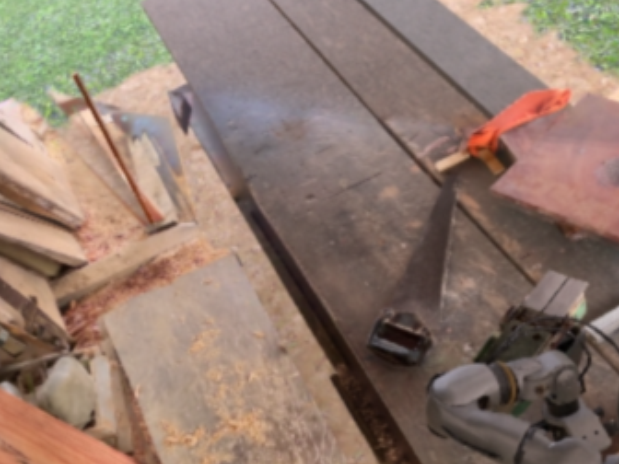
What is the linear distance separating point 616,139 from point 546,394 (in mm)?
817

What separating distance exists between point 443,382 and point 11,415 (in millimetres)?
1454

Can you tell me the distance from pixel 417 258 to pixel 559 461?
0.820 meters

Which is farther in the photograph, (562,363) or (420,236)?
(420,236)

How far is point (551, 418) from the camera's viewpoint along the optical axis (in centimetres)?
145.9

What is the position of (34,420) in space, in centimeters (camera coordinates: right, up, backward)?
(-69.9, -48.0, -253.1)

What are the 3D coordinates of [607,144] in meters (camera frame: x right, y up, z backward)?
(0.617, 0.181, -2.043)

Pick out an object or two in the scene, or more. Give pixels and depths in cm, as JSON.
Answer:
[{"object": "grey stone", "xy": [69, 402], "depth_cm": 283.8}, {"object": "red wooden board", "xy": [568, 148], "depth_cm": 207.0}, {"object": "black handled hand saw", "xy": [420, 301], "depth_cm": 194.1}, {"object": "orange leaning plank", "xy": [4, 437], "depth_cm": 234.1}]

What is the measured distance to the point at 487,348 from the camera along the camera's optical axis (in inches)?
65.29

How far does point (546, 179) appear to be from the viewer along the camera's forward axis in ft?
6.620

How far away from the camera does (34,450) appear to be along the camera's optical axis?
240.8cm

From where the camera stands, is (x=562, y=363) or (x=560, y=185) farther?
(x=560, y=185)

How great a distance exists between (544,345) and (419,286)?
427 millimetres

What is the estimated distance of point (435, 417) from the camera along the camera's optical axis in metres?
1.334

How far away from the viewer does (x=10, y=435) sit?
7.773 feet

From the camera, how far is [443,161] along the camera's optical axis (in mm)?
2239

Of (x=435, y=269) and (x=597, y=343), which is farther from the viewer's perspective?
(x=435, y=269)

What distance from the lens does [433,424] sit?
4.403 feet
